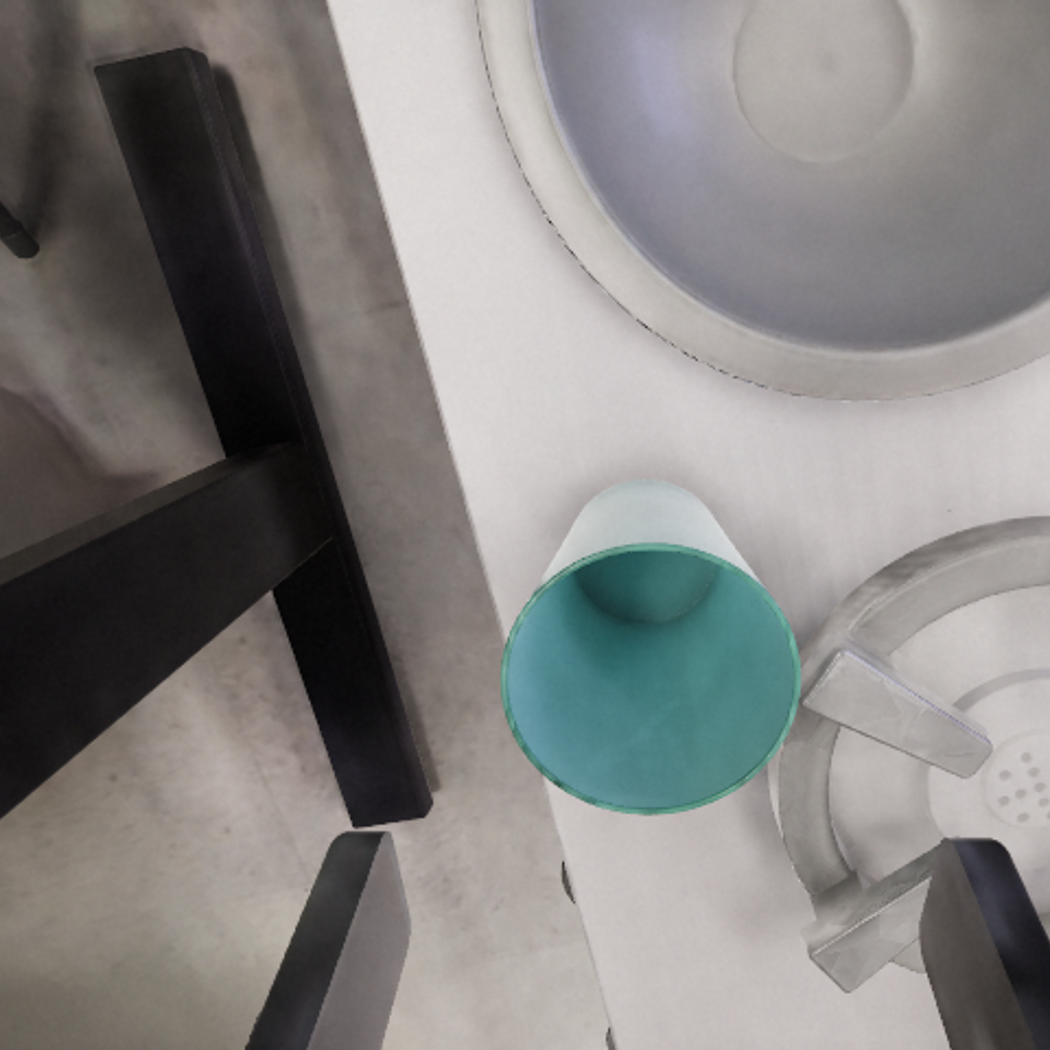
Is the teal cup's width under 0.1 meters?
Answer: yes
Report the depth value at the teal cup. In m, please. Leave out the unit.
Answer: 0.164
